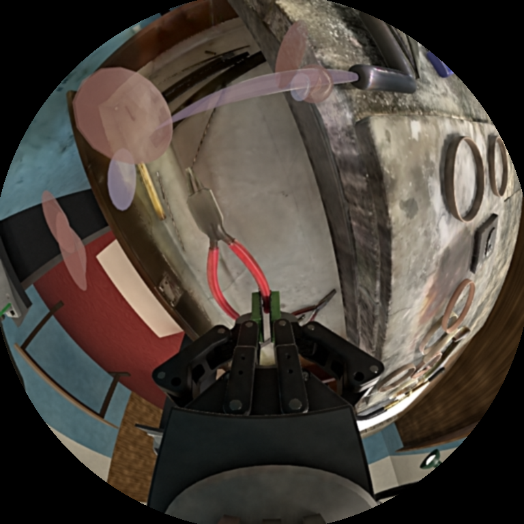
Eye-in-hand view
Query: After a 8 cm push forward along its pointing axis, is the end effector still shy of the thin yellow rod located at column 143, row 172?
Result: Yes.
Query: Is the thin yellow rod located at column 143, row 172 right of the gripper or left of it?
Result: With respect to the fingers, the thin yellow rod located at column 143, row 172 is located on the left.
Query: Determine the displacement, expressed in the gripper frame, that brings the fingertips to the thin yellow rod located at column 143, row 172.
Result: Measured from the fingertips in the gripper's frame, the thin yellow rod located at column 143, row 172 lies 19.6 cm left, 13.1 cm up and 13.7 cm forward.
